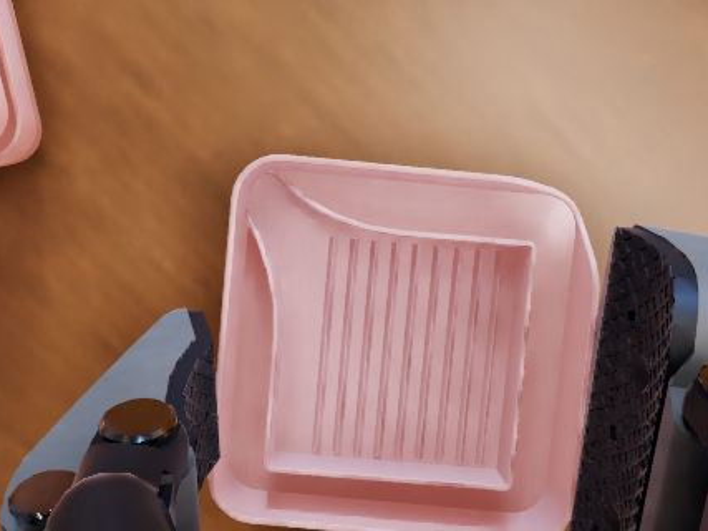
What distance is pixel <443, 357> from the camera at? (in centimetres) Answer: 14 centimetres, roughly.
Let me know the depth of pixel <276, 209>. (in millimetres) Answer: Estimated at 134 millimetres.
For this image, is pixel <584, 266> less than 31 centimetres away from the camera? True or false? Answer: true
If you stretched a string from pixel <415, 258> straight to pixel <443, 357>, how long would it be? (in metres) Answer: I'd say 0.02 metres.
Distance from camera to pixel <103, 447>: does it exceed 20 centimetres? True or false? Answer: false
